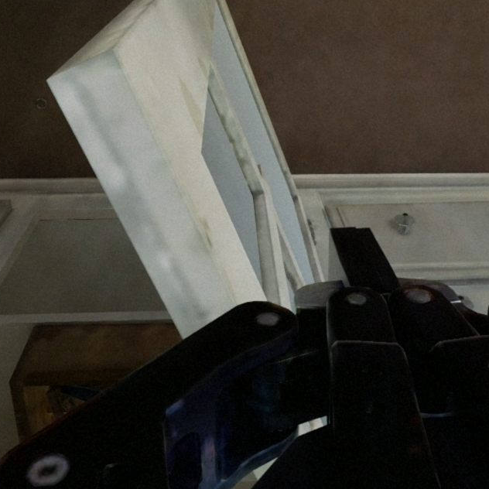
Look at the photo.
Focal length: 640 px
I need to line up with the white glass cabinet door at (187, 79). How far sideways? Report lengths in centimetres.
5.3 cm left
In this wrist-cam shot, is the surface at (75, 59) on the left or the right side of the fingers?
left
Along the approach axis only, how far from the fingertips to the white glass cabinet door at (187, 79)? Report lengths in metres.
0.150 m
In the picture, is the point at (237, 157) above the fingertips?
yes
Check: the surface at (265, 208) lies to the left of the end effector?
yes
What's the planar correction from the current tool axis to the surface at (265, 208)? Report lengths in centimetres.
1.0 cm left; 8.3 cm down
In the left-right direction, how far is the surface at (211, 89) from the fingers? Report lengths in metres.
0.047 m left
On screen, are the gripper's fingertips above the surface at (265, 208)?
no
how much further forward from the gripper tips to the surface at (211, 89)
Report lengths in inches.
11.3 in
